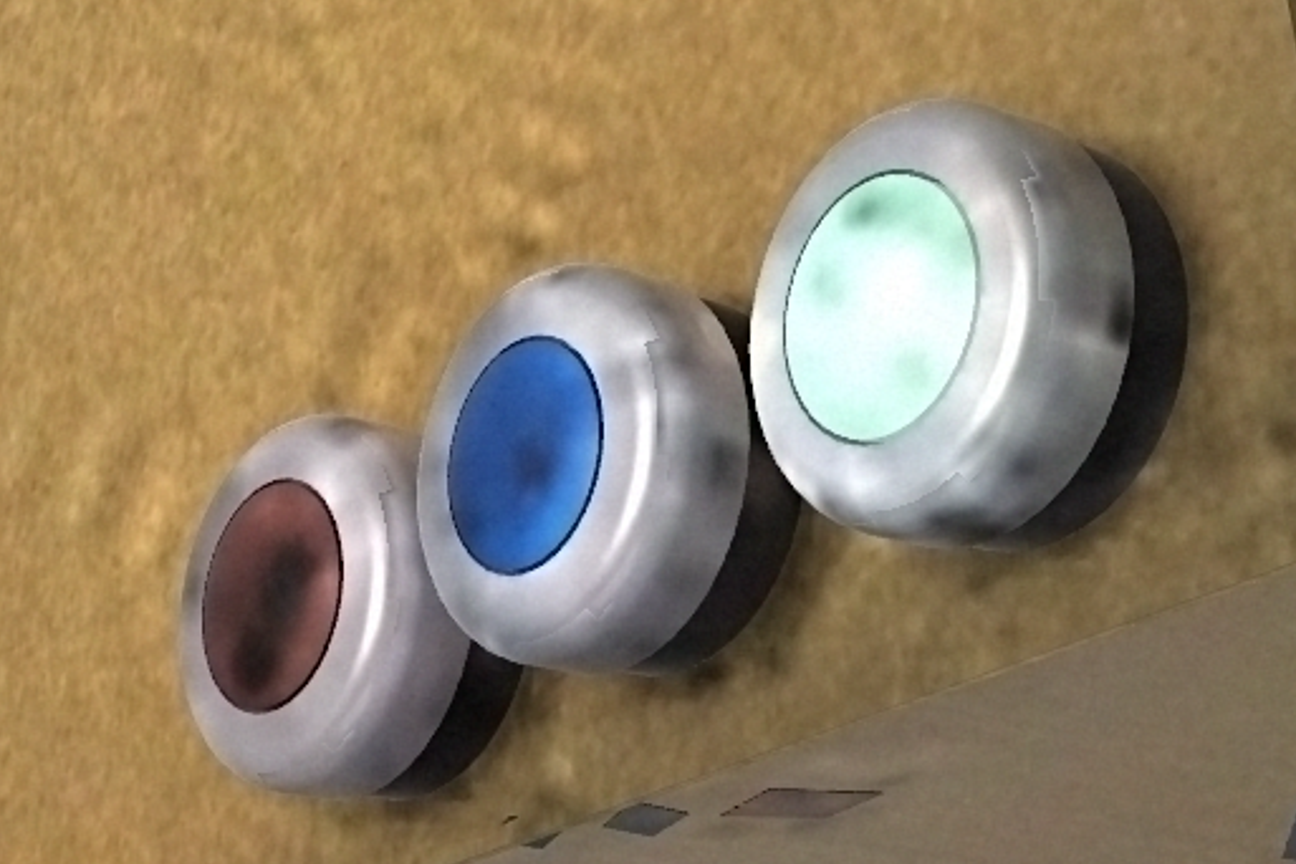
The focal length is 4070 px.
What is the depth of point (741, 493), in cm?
70.6
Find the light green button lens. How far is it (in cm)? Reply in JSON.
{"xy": [867, 342], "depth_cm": 65.5}
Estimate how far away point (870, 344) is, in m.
0.66
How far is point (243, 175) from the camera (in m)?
0.87
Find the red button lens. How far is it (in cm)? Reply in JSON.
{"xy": [274, 615], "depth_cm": 76.4}
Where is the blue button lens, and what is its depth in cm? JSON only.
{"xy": [529, 413], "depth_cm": 71.8}
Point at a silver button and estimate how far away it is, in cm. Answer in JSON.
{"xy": [1016, 400], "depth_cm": 63.5}
